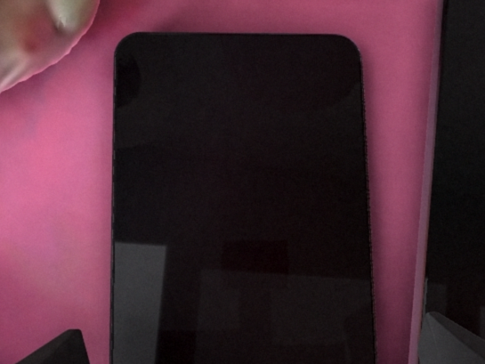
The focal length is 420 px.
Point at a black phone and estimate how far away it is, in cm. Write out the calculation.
Position in the image: (271, 173)
Edges: (111, 229), (370, 229)
Apparent span = 370 - 111 = 259 px
Actual span ≈ 8.0 cm
Distance from the camera = focal length × actual span / apparent span = 420 × 8.0 / 259 = 13.0 cm
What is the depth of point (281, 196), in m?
0.131
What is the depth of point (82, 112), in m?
0.139
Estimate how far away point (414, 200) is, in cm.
14.4
